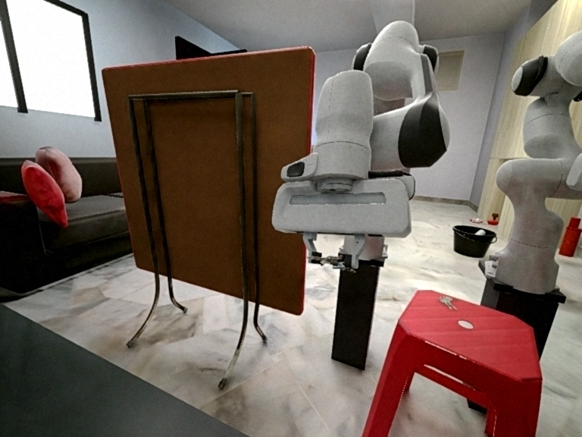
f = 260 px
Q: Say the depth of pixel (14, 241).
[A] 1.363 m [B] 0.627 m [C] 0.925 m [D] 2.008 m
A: A
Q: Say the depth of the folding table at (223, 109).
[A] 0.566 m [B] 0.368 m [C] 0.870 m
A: C
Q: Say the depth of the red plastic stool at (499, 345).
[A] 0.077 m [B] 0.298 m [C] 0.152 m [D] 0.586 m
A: D
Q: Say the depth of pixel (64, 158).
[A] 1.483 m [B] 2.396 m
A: A
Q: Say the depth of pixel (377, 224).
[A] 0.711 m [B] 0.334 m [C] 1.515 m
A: B
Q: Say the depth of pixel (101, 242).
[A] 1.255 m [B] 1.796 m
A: B
